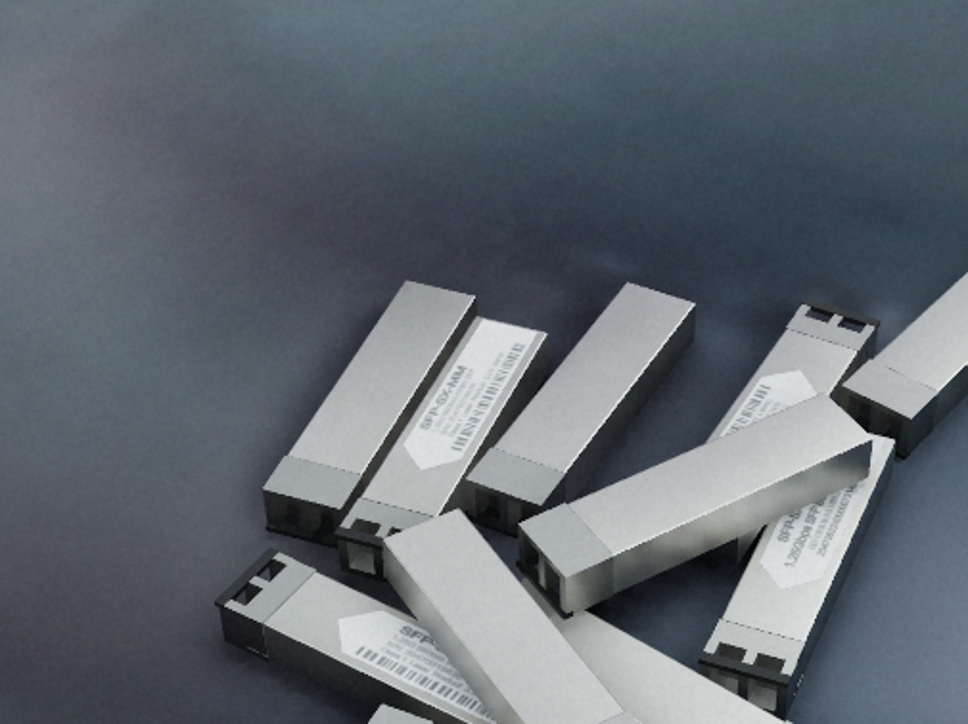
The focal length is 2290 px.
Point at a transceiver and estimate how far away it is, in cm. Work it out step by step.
Position in the image: (771, 657)
Edges: (757, 544), (845, 583)
Apparent span = √((845 − 757)² + (583 − 544)²) = 96 px
Real span ≈ 1.5 cm
Depth = focal length × real span ÷ apparent span = 2290 × 1.5 ÷ 96 = 35.8 cm
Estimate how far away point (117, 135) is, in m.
0.442
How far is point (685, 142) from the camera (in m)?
0.440
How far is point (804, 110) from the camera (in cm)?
44.7
